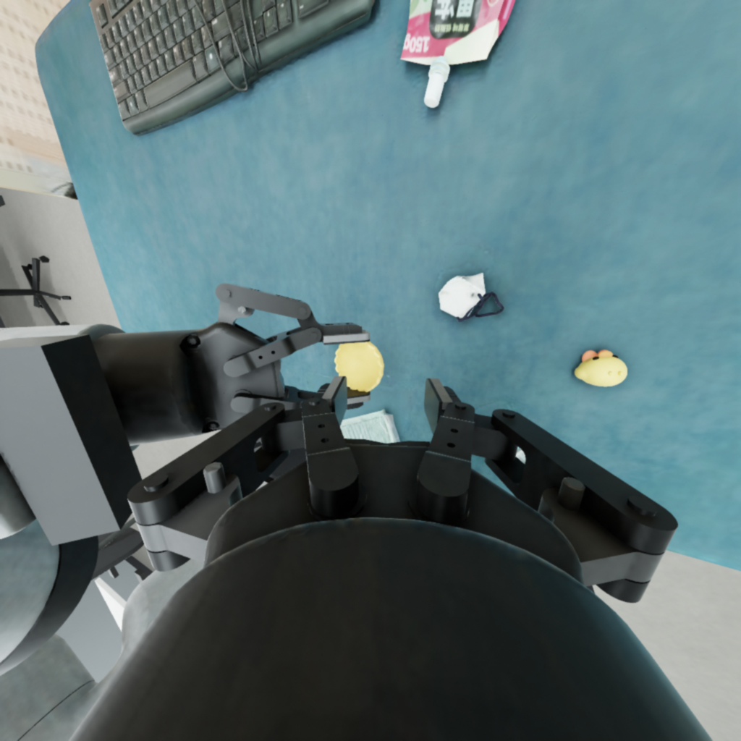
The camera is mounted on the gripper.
**Question:** Robot, how far are your fingertips from the yellow animal toy at pixel 602,362, in mm? Digits only.
**Answer:** 215

**Question:** What's the planar correction from the current tool axis to the point at 572,45, in mm?
**Answer:** 142 to the right; 244 up

**Question:** How far forward must the end effector still travel before its fingertips draw level with the point at 424,8, in mm? Digits only.
**Answer:** 151

